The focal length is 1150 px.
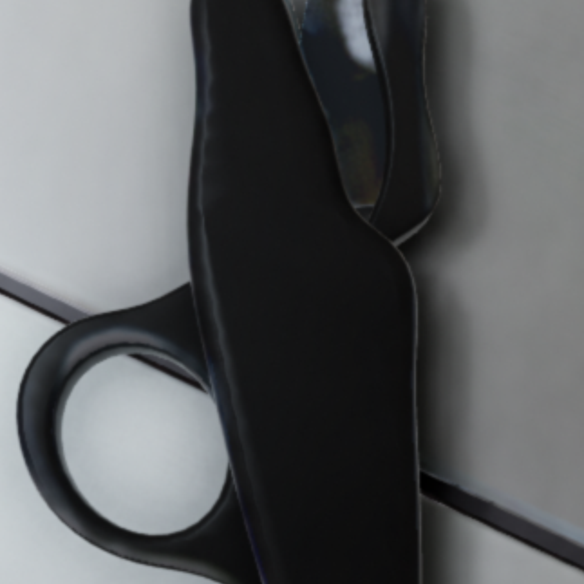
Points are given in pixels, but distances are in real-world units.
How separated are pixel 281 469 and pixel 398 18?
0.06 meters

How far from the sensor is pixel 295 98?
14.4 centimetres

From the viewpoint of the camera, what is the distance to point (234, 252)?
0.14m

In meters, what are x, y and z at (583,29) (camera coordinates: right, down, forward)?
(0.039, -0.035, 0.160)

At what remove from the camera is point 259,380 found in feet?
0.45

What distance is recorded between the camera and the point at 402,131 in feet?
0.48

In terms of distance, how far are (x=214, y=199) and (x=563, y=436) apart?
0.05 metres

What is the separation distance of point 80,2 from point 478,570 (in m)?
0.09

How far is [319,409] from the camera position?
137 millimetres

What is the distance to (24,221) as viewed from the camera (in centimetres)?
15.3

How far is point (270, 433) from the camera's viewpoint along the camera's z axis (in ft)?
0.45

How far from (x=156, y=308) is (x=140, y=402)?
0.049 ft

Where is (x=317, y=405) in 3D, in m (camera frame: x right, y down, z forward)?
(0.003, 0.014, 0.137)

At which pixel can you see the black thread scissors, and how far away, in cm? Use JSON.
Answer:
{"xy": [326, 329], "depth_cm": 13.9}

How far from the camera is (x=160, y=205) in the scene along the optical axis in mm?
154
